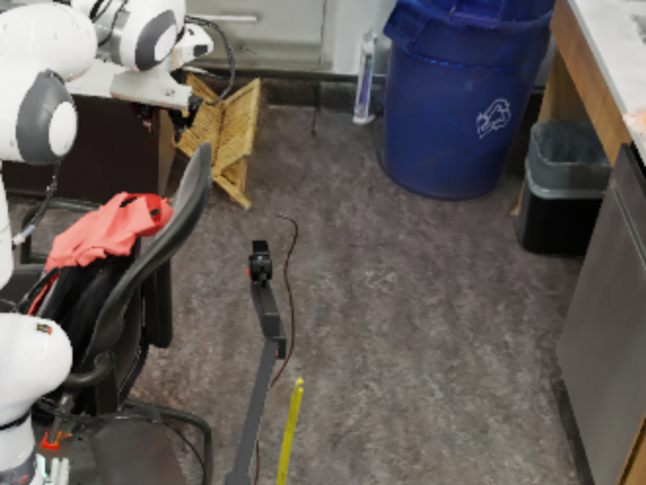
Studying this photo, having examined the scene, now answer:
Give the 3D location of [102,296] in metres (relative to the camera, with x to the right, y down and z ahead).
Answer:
(-0.429, 0.106, 2.169)

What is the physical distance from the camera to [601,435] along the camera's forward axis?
2.760m

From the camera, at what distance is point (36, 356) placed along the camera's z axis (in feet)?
4.887

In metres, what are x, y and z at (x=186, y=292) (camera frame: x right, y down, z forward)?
(-0.418, 0.155, 3.422)

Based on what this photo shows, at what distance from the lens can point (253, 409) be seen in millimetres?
1548

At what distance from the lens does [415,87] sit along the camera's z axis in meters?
3.725

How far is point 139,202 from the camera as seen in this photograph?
85.64 inches

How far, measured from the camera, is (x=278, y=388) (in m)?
3.126

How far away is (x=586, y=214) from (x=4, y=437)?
8.106 feet

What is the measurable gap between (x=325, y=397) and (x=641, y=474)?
0.934m

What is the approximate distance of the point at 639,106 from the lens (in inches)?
110.05

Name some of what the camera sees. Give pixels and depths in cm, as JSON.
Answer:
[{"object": "dishwasher door", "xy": [615, 368], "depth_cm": 269.9}, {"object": "pink cloth", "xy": [120, 235], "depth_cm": 216.1}, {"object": "black chair", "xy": [124, 341], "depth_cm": 251.0}]

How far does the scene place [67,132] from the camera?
1.440m

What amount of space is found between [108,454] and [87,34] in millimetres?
733
